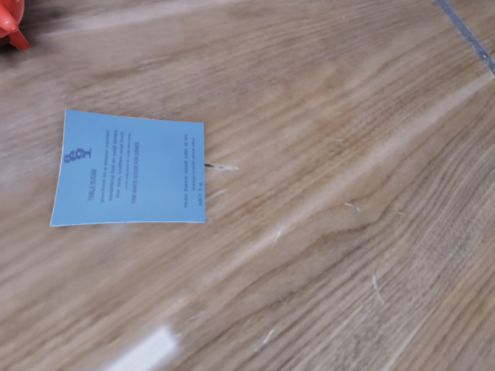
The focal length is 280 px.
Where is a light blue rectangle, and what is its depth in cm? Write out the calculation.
Pixel: (128, 155)
Endpoints: (127, 117), (127, 222)
Size in pixels = 222 - 117 = 105 px
True size ~ 6.3 cm
Distance = focal length * true size / size in pixels = 280 * 6.3 / 105 = 16.8 cm
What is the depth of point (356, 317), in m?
0.180
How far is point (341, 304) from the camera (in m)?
0.179
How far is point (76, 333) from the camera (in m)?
0.132
